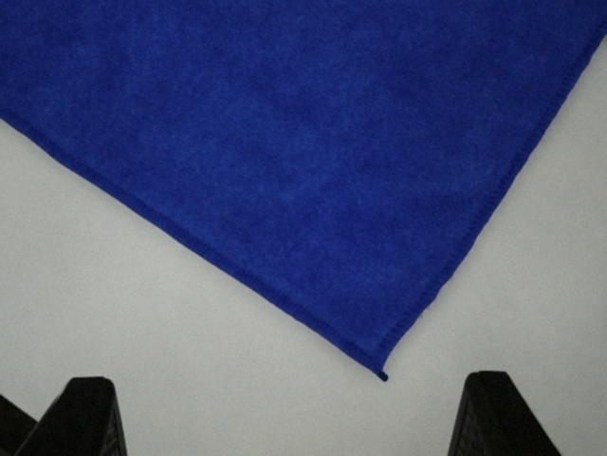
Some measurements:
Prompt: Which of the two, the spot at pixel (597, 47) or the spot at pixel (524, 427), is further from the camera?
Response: The spot at pixel (597, 47).

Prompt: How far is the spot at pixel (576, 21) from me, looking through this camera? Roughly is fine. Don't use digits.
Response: Thirty-five centimetres.

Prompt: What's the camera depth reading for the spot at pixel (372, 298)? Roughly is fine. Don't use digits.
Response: Thirty-two centimetres.

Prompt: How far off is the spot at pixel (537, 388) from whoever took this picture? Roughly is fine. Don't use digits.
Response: Thirty-one centimetres.

